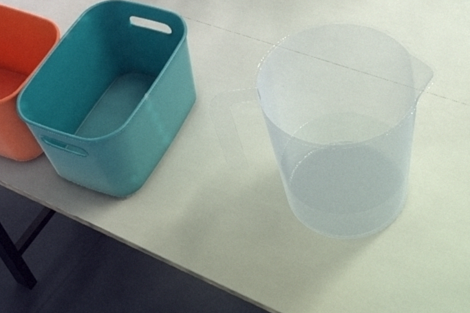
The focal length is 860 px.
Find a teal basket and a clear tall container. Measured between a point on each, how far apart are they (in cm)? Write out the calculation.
Teal basket: at (104, 131), depth: about 130.5 cm
Clear tall container: at (327, 135), depth: about 115.4 cm
Offset in the image plane: about 31.7 cm
Depth offset = 130.5 - 115.4 = 15.1 cm
Distance = sqrt(offset in the image plane^2 + depth offset^2) = sqrt(31.7^2 + 15.1^2) = 35.1 cm
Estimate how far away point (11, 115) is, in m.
1.21
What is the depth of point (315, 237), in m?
1.12
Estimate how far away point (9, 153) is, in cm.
128.1
